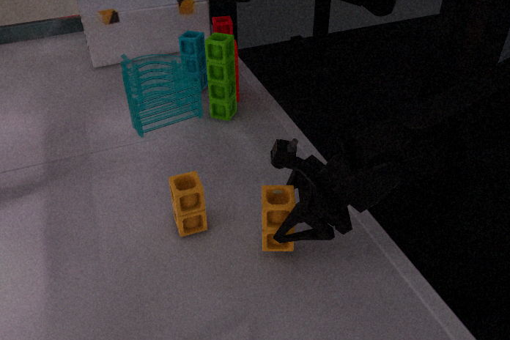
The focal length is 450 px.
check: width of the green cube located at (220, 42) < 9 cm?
Yes.
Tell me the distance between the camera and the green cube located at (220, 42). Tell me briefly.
Looks like 86.1 cm.
